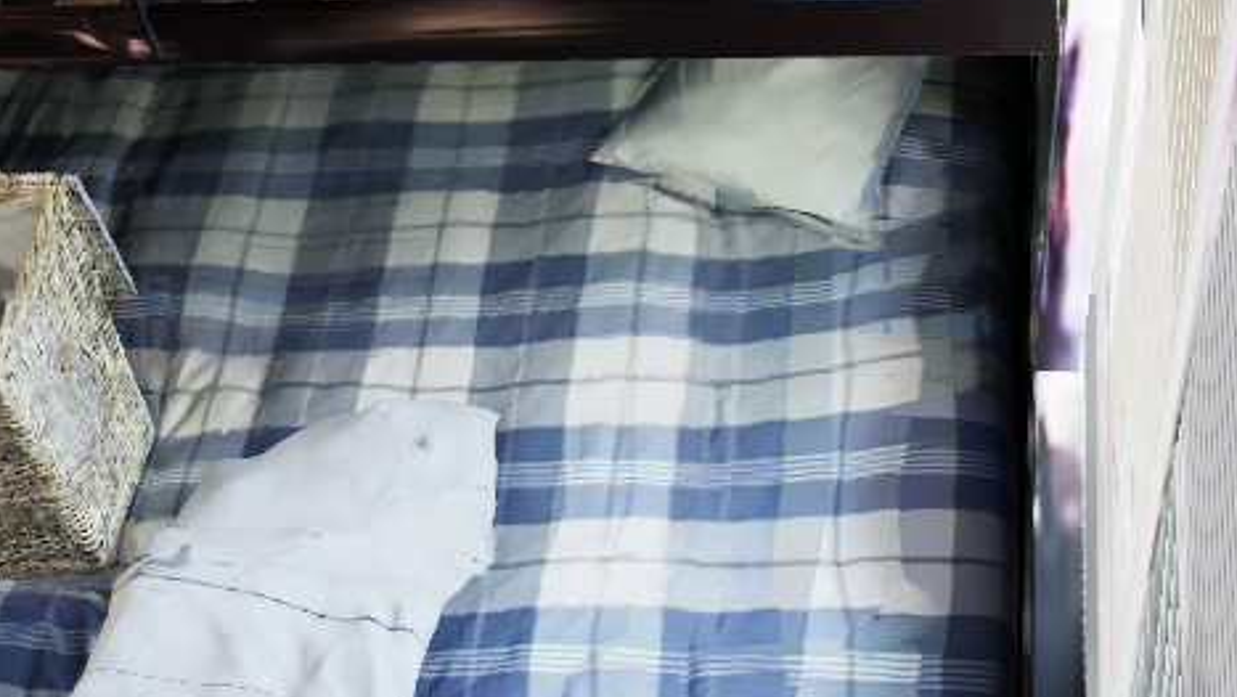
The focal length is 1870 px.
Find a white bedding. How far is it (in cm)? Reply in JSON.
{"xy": [300, 674], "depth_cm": 233.9}
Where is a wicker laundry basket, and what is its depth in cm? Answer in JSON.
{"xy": [19, 319], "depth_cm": 229.8}
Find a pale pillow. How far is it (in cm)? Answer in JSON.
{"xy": [819, 104], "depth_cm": 276.6}
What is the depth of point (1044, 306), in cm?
219.7
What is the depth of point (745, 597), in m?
2.402
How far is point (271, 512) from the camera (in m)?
2.523
